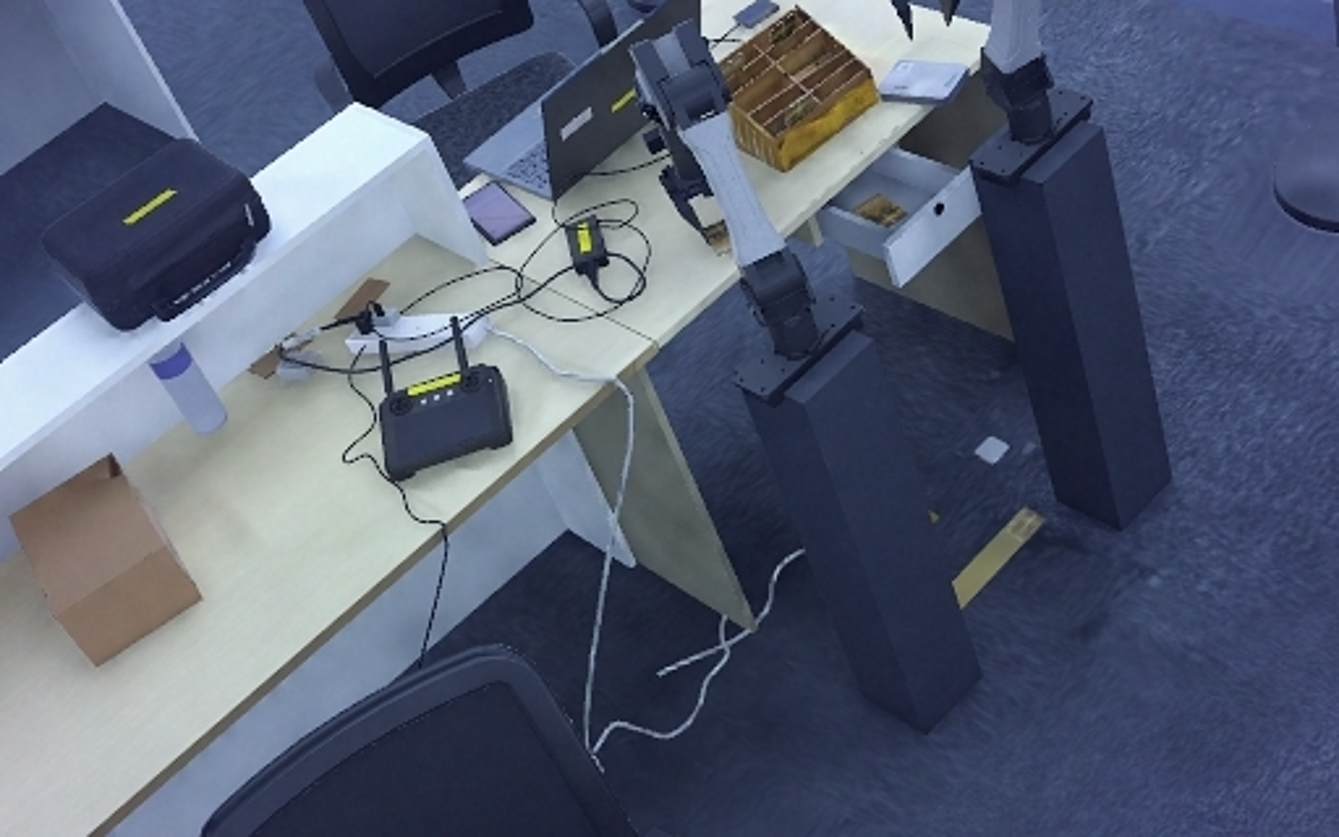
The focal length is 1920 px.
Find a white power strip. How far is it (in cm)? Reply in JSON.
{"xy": [398, 346], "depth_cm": 291.6}
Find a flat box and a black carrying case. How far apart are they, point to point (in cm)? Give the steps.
Flat box: pixel (914, 77), depth ≈ 298.8 cm
Black carrying case: pixel (207, 228), depth ≈ 272.1 cm
Difference across the image ≈ 106.7 cm
Depth difference = 298.8 - 272.1 = 26.7 cm
Distance = sqrt(difference across the image^2 + depth difference^2) = sqrt(106.7^2 + 26.7^2) = 110.0 cm
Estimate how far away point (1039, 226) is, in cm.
279.2
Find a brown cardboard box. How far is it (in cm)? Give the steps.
Pixel: (111, 579)
Edges: (44, 597), (162, 523)
Size in the image = sqrt((162 - 44)^2 + (597 - 523)^2) = 139 px
Actual size ≈ 19.4 cm
Depth = focal length * actual size / size in the image = 1920 * 19.4 / 139 = 268.0 cm
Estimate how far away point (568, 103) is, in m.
2.921
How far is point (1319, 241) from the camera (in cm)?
355.6
